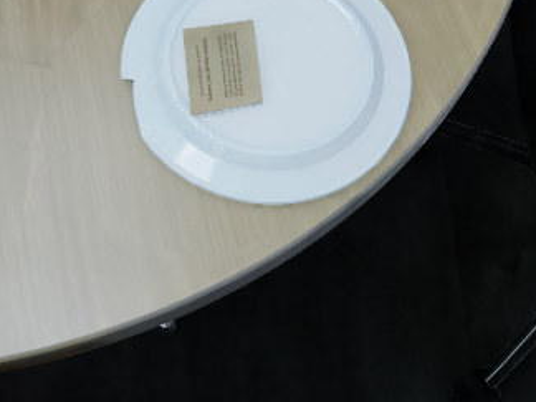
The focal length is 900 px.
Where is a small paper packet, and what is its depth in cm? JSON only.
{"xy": [219, 65], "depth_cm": 56.2}
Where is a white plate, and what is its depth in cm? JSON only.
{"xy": [318, 20], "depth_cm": 59.2}
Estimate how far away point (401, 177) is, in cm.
135.9
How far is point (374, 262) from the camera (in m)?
1.293
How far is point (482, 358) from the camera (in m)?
1.250
